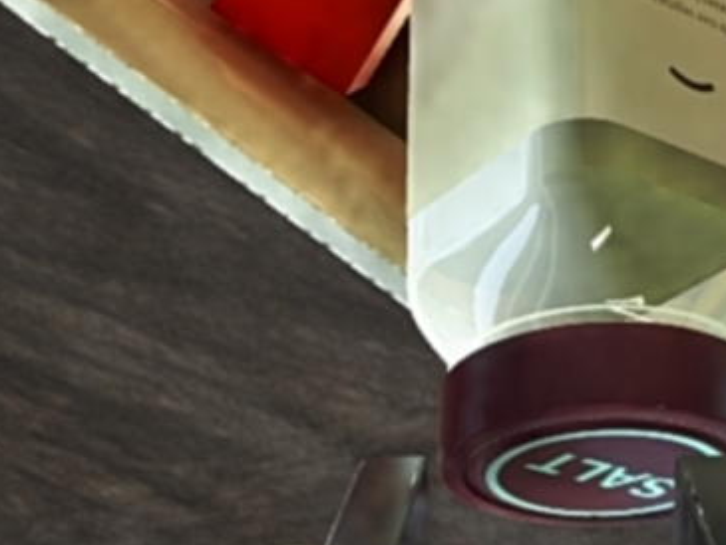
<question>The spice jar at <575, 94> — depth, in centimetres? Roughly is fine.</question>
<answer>21</answer>
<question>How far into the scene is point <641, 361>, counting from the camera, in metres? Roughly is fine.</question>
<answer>0.20</answer>
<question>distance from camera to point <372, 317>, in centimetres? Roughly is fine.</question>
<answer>32</answer>
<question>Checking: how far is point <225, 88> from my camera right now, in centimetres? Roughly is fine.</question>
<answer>27</answer>
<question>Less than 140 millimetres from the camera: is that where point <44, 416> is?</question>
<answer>No.</answer>
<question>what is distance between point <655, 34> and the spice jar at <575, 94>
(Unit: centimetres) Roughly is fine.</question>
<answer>2</answer>
